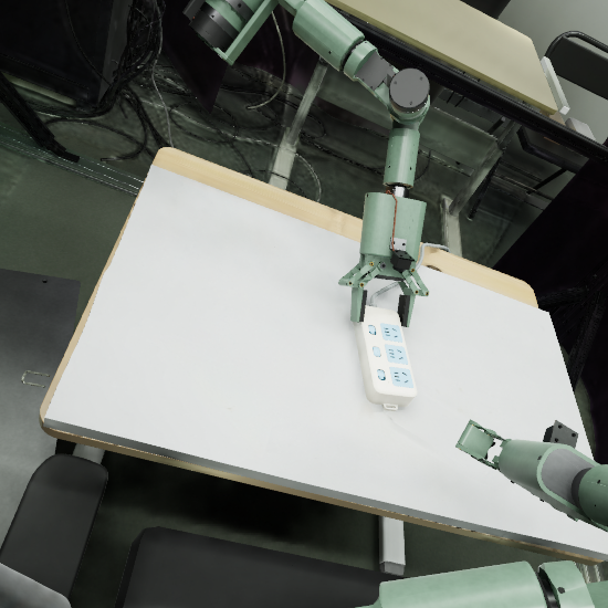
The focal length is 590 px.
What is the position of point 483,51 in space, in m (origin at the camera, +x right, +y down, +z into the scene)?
(0.565, -0.791, 1.855)

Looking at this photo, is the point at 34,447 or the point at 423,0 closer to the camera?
the point at 34,447

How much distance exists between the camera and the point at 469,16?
80.89 inches

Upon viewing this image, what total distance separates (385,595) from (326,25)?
0.773 metres

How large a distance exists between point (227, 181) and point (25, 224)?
0.849 metres

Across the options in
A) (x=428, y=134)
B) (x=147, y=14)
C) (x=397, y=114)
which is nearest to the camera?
(x=397, y=114)

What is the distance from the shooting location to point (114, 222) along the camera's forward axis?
1.795 metres

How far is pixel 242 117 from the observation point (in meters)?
2.453

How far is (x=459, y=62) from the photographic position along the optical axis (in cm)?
170.3

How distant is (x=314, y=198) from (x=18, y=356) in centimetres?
146.0

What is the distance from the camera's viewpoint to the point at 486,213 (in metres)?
2.718

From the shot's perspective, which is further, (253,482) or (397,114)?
(397,114)

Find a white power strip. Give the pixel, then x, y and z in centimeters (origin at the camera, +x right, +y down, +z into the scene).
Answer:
[390,366], at (12.7, 9.1, 86.0)

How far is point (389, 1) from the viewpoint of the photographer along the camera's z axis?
180.9 cm

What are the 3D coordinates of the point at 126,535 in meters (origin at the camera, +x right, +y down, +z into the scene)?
(-0.362, 0.475, 1.224)

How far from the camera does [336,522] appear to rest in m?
1.414

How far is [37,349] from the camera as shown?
1.012 meters

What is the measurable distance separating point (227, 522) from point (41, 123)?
4.210ft
